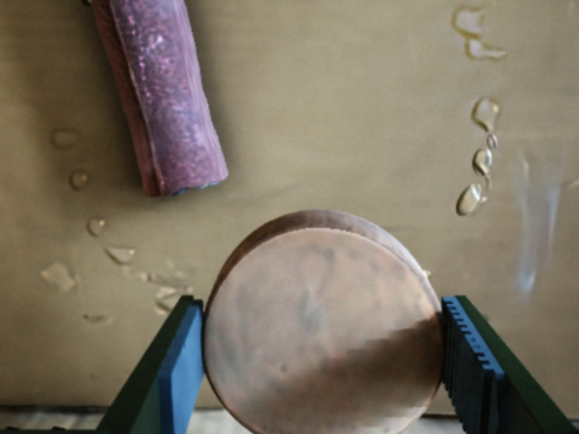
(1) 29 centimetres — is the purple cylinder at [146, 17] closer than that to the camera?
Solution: Yes
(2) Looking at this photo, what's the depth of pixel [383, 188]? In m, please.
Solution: Approx. 0.254 metres
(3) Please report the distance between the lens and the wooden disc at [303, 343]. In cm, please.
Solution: Approx. 17.7 centimetres
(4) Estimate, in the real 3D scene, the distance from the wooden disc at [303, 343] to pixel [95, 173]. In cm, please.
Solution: Approx. 12.3 centimetres
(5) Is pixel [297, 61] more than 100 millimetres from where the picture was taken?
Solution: Yes
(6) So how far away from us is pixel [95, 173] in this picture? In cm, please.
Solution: Approx. 25.1 centimetres
